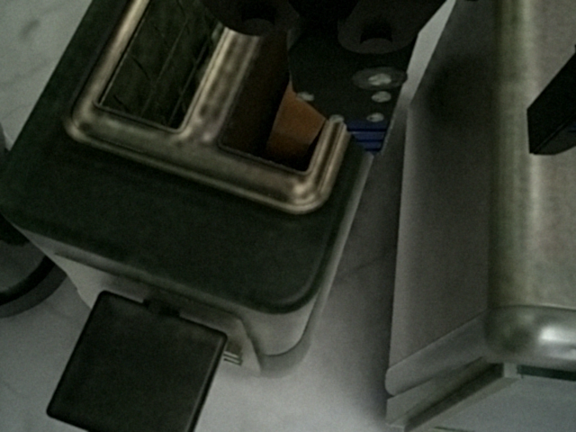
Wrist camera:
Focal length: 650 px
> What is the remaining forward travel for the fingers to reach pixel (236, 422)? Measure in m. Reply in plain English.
Looks like 0.241 m.
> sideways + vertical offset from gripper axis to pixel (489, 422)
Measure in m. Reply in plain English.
Move 0.043 m to the right and 0.092 m down to align with pixel (489, 422).
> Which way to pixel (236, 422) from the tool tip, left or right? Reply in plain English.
Left, that's it.
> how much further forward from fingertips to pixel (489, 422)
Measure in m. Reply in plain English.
0.154 m more.
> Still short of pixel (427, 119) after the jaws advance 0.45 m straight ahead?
Nope.
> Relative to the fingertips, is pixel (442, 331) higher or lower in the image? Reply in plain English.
In the image, pixel (442, 331) appears lower than the fingertips.
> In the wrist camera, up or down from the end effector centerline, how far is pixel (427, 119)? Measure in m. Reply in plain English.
About 0.073 m up.
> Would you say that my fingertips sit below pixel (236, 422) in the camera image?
Nope.
